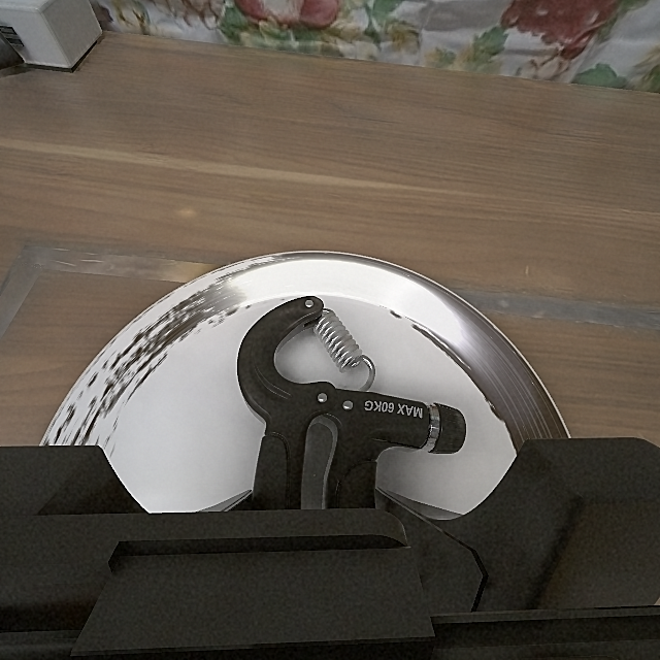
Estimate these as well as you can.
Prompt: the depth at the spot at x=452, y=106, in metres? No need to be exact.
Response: 0.32 metres.

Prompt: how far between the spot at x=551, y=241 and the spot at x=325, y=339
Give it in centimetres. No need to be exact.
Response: 20 centimetres.

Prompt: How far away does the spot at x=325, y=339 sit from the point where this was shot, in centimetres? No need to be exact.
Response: 17 centimetres.

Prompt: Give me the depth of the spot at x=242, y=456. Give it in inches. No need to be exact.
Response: 7 inches.

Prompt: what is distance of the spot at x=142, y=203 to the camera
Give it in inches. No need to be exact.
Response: 10 inches.

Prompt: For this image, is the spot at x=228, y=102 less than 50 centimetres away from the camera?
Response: Yes.

